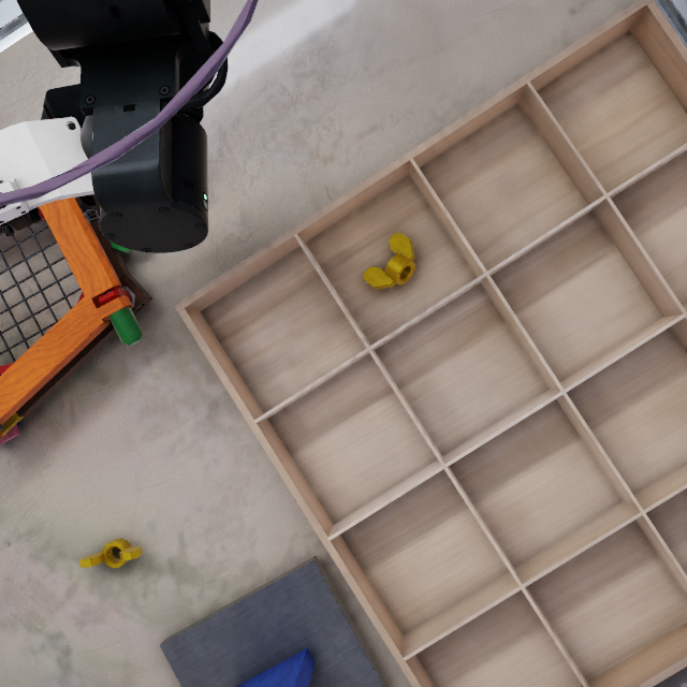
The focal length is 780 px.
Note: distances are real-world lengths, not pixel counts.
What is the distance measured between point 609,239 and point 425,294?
6.21 inches

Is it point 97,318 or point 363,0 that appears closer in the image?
point 97,318

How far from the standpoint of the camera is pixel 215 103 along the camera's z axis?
26.66 inches

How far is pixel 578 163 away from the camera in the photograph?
0.61 metres

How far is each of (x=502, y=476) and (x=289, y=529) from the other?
0.19m

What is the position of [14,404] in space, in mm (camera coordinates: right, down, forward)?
(-265, 49, 625)

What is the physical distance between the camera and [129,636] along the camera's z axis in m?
0.67

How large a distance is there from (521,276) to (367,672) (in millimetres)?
351

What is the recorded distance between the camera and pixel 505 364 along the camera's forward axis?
2.128 feet

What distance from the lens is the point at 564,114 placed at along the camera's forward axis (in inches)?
25.56

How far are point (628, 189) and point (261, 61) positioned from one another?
0.33 metres

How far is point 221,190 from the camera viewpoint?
2.214 feet

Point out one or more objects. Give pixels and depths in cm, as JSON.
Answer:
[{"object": "wing nut", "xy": [398, 273], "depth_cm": 63.2}, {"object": "cap", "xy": [129, 330], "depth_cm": 62.2}, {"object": "racket", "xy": [2, 367], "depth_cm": 64.7}]

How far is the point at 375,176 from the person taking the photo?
61.4 cm

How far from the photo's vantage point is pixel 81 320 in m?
0.62

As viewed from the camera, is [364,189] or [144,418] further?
[144,418]

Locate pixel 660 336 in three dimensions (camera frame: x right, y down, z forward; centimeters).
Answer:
(26.1, -0.6, 63.9)
